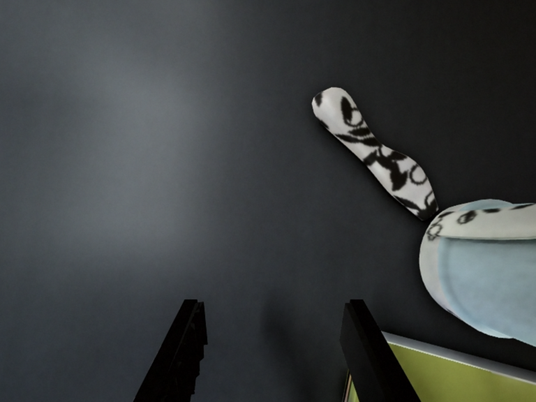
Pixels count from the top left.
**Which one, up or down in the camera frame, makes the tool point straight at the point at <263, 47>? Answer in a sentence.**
For the fingers to point right at the point at <263, 47>, the wrist-cam view says move up.

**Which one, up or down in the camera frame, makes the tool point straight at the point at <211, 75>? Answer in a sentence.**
For the fingers to point right at the point at <211, 75>, the wrist-cam view says move up.

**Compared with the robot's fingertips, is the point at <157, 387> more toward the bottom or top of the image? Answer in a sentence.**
The point at <157, 387> is closer to the bottom edge than the robot's fingertips.

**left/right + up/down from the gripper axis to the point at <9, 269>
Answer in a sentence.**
The in-plane displacement from the gripper axis to the point at <9, 269> amounts to 216 millimetres to the left and 15 millimetres down.

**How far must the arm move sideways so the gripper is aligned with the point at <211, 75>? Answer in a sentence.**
The lateral move that lines the hand up with the point at <211, 75> is 54 millimetres to the left.

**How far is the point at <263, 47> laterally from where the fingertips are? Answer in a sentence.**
I need to move sideways to line up with the point at <263, 47>, and the move is 7 millimetres to the left.

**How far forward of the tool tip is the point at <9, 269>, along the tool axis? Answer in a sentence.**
Ignoring sideways offset, the point at <9, 269> is ahead of the fingertips along the tool axis by 63 millimetres.

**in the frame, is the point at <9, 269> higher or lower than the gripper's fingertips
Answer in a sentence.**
In the frame, the point at <9, 269> appears higher than the gripper's fingertips.

